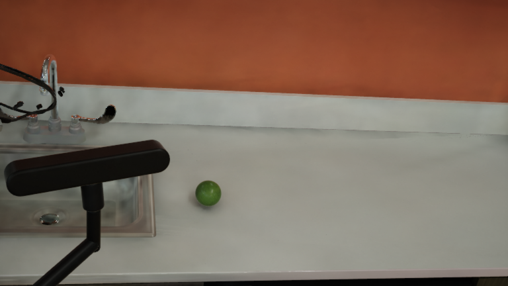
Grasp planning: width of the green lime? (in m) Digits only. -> 0.06
